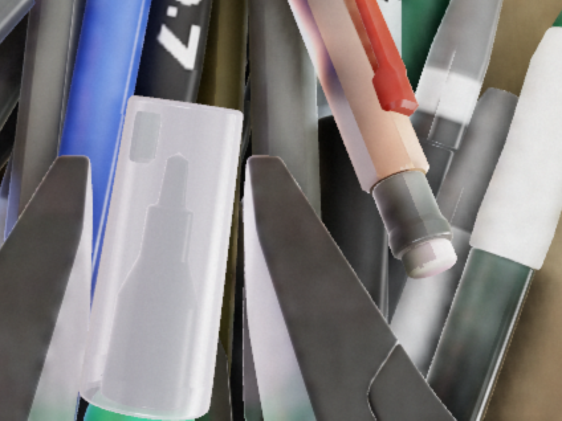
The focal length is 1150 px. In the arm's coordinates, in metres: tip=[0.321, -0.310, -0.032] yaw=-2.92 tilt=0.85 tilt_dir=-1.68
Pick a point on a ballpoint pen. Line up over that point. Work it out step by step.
Ballpoint pen: pixel (552, 106)
Where the gripper would land: (149, 180)
Offset right in the picture ~ 0.057 m
Offset up in the picture ~ 0.011 m
Picture right, in the arm's axes = (cos(yaw), sin(yaw)) = (cos(-2.92), sin(-2.92)) = (-0.976, -0.220)
Picture up, in the arm's axes = (-sin(yaw), cos(yaw)) = (0.220, -0.976)
Move = offset right * picture right + offset up * picture up = 0.057 * (-0.976, -0.220) + 0.011 * (0.220, -0.976) = (-0.053, -0.023) m
Goal = tip + move = (0.321, -0.310) + (-0.053, -0.023) = (0.268, -0.333) m
Distance to move = sqrt((-0.053)**2 + (-0.023)**2) = 0.058 m
Lined up before moving (within 0.02 m)? 0.058 >= 0.02, so no
